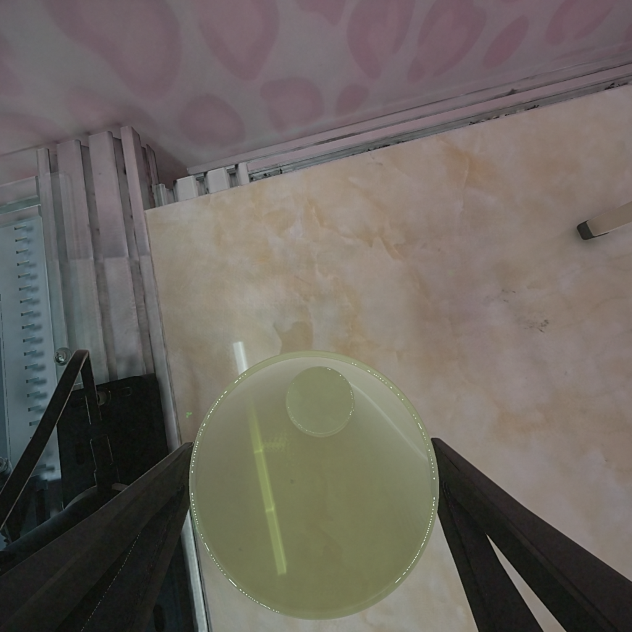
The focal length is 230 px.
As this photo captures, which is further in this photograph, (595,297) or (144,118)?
(144,118)

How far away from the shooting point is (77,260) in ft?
0.628

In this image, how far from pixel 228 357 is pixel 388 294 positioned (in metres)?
0.131

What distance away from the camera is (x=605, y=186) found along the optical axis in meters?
0.178

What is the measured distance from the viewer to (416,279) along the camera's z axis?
176 millimetres

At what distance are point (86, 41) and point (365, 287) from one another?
25.3 centimetres

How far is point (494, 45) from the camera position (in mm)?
214

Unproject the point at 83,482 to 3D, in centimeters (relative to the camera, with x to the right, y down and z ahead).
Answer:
(-16.2, 11.6, 16.0)

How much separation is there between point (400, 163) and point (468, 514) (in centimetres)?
22.1

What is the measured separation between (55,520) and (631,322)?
38.5cm

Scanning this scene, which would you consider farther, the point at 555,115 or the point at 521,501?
the point at 555,115

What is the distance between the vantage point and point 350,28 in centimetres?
17.9

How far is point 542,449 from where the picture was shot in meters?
0.158

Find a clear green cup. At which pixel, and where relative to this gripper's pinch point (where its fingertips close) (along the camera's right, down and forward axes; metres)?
(324, 431), offset (0.008, 0.026, 0.070)

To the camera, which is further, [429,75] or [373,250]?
[429,75]

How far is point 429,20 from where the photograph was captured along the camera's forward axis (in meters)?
0.186

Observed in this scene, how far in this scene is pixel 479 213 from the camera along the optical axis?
180 millimetres

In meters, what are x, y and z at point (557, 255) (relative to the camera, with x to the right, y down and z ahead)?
(0.182, -0.046, 0.173)
